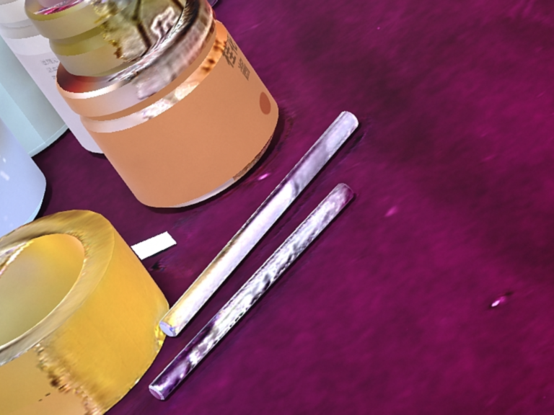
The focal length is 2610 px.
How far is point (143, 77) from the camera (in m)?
1.223
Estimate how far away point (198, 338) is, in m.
1.158
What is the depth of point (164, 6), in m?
1.224
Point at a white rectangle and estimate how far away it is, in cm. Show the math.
Pixel: (154, 244)
Edge pixels: (136, 253), (172, 237)
Size in the image = √((172 - 136)² + (253 - 237)²) = 39 px
Physical size ≈ 2.0 cm
Distance = focal length × physical size / size in the image = 2610 × 2.0 / 39 = 133.8 cm
